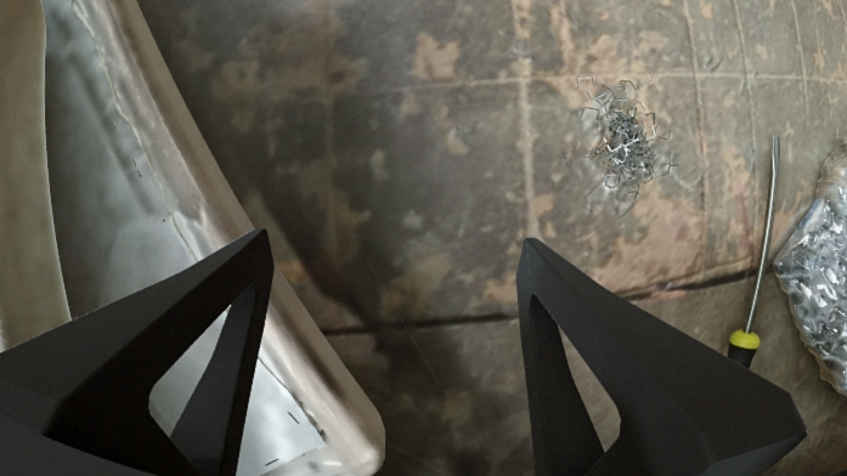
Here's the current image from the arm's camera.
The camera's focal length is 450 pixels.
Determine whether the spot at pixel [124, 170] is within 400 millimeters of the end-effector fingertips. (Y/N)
Y.
